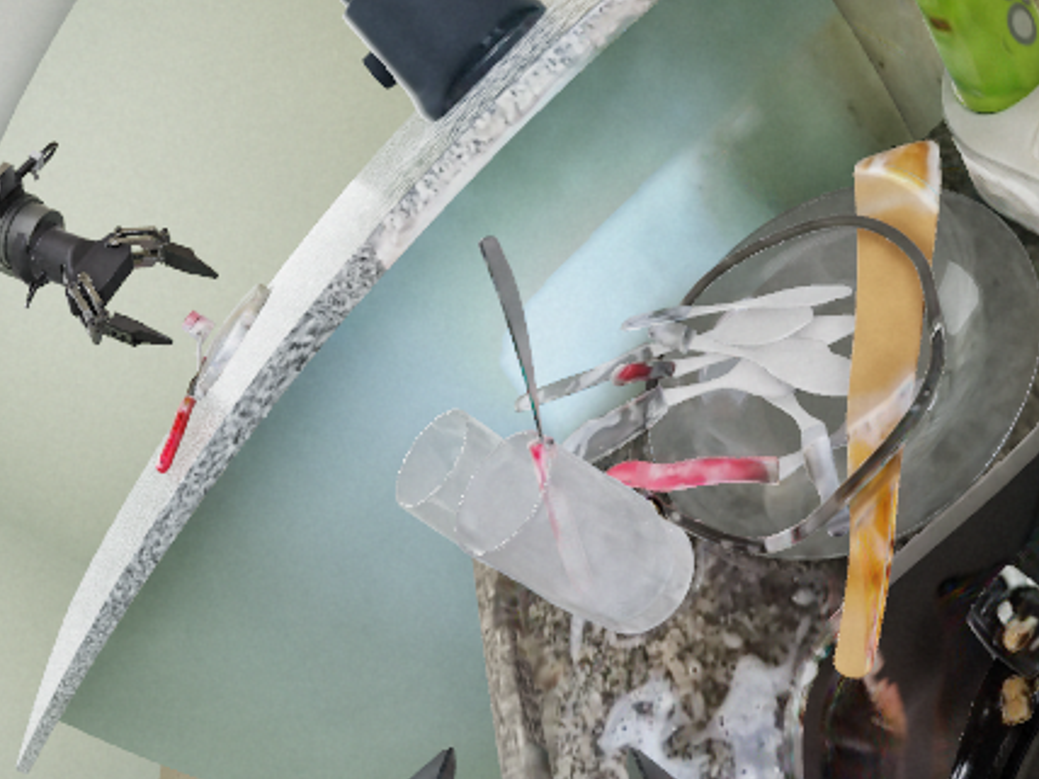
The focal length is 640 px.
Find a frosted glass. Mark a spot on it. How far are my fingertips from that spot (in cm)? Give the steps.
Where the fingertips would meet: at (541, 760), depth ≈ 13.1 cm
Frosted glass: at (542, 547), depth ≈ 27.8 cm
Ahead = object depth - fingertip depth = 27.8 - 13.1 = 14.7 cm
Right of the fingertips ≈ 0.2 cm
Down from the fingertips ≈ -2.1 cm
Distance = sqrt(ahead^2 + right^2 + down^2) = sqrt(14.7^2 + 0.2^2 + (-2.1)^2) = 14.9 cm
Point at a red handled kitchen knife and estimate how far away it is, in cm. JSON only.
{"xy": [506, 275], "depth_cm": 25.0}
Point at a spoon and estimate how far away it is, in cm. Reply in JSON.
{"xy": [833, 367], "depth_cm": 31.8}
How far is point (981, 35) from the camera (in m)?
0.221
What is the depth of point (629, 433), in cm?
36.7
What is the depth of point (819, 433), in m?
0.290
